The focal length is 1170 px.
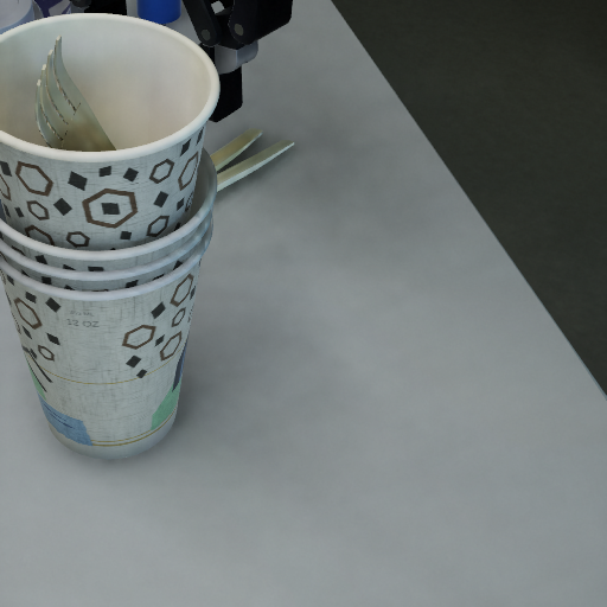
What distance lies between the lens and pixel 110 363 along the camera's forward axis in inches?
17.96

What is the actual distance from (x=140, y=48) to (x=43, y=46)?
0.036 m

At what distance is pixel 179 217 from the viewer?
428 mm

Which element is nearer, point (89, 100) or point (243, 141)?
point (89, 100)

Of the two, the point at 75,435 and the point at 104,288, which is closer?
the point at 104,288

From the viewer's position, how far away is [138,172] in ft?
1.280

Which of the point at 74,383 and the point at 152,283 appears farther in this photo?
the point at 74,383

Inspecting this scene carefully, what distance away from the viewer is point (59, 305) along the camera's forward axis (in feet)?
1.410

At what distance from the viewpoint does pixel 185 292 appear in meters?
0.454

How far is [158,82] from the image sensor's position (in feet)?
1.468

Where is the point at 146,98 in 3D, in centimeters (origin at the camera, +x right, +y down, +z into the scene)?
(-6.1, -8.0, 45.5)

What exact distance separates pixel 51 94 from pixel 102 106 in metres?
0.082

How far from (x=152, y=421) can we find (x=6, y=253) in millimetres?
114

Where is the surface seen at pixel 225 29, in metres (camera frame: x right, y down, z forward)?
(-0.033, -0.117, 0.495)

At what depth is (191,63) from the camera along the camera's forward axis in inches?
16.93

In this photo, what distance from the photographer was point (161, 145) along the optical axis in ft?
1.258

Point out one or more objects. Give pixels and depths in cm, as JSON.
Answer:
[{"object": "paper cup", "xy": [49, 273], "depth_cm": 41.5}, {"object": "cream fork", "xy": [85, 136], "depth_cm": 40.0}, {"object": "cream spoon", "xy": [235, 173], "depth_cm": 64.6}]

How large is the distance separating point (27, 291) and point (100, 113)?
0.262ft
